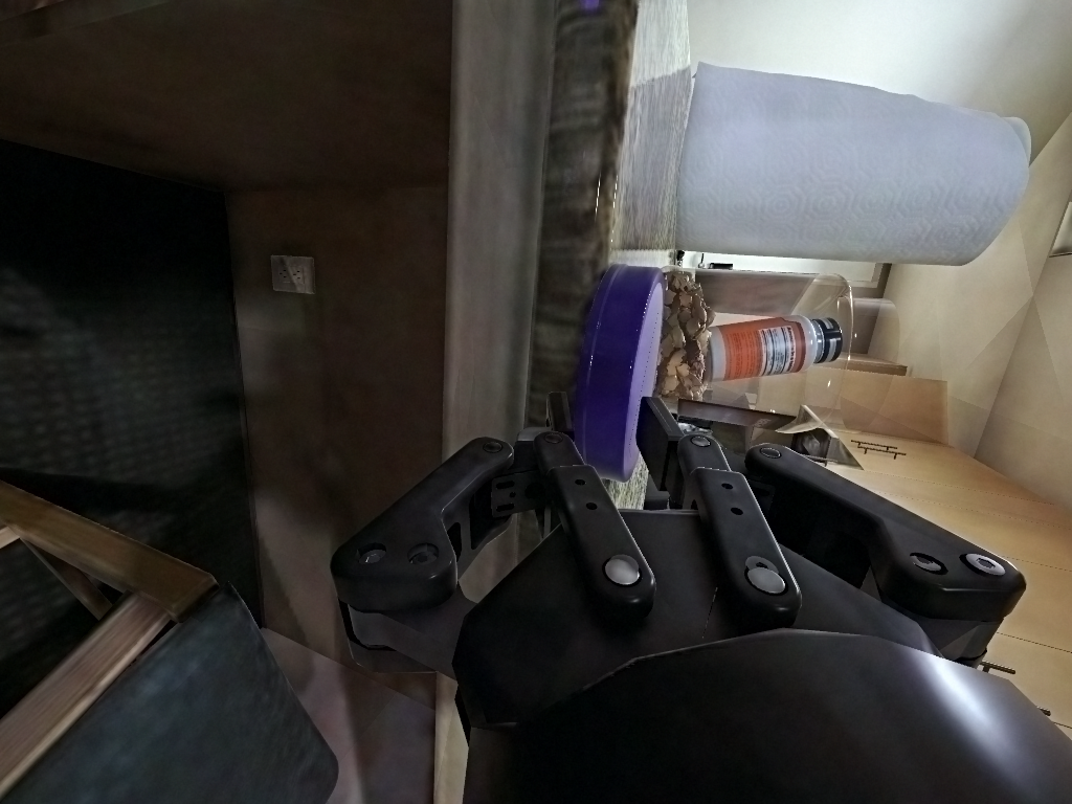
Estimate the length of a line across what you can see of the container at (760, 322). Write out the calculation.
Actual size ≈ 12.6 cm
Opposite edges: (771, 430), (782, 272)
Size in pixels = √((782 - 771)² + (430 - 272)²) = 158 px
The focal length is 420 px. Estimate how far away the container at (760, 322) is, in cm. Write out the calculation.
Depth = focal length × actual size / size in pixels = 420 × 12.6 / 158 = 33.5 cm
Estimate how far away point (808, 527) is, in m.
0.12
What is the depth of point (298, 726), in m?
0.53
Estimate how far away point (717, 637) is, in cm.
7.0
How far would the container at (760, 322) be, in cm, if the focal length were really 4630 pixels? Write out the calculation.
Depth = focal length × actual size / size in pixels = 4630 × 12.6 / 158 = 369.2 cm
